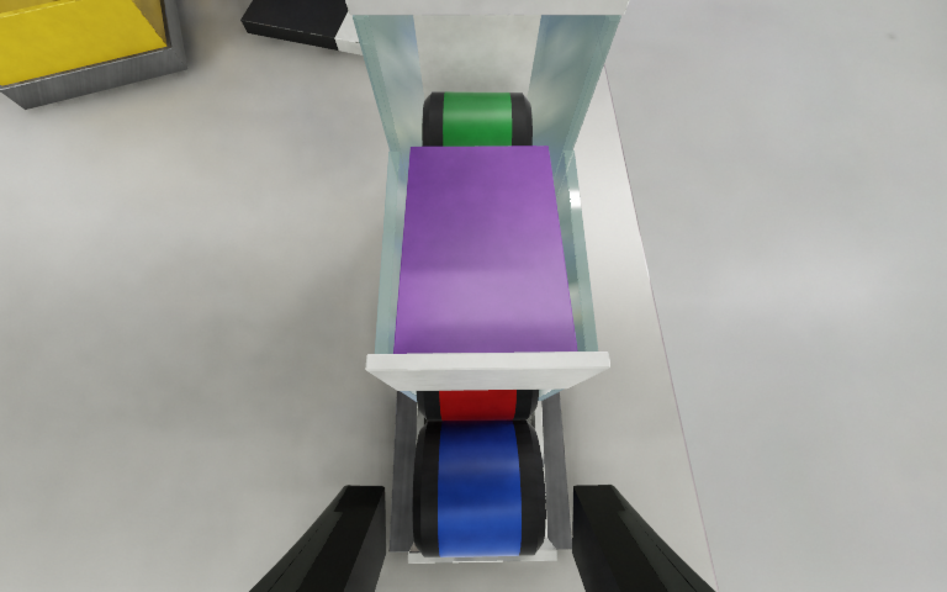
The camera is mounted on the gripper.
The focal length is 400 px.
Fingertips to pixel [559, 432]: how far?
The fingertips are 0.050 m from pixel [559, 432].
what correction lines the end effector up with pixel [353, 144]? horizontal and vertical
Just 0.064 m to the left and 0.134 m up.
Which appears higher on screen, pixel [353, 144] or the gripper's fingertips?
Pixel [353, 144] is higher in the shot.
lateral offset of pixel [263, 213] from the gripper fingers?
0.103 m to the left, approximately.
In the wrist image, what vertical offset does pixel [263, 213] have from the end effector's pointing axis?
Approximately 0.096 m up.
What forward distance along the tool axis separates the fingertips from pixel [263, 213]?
Estimated 0.086 m.
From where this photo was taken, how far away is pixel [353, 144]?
It's 0.207 m away.
